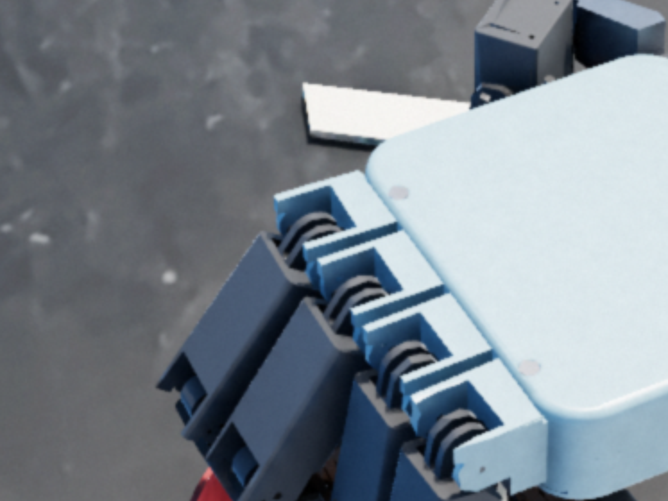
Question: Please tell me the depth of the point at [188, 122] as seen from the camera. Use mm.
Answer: 1020

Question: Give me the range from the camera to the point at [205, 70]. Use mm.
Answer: 1029

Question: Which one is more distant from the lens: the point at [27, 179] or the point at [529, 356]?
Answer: point at [27, 179]

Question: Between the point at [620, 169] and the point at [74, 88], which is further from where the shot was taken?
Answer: point at [74, 88]

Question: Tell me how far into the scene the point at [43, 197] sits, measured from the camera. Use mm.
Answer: 1006

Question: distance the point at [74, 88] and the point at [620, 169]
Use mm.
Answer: 247

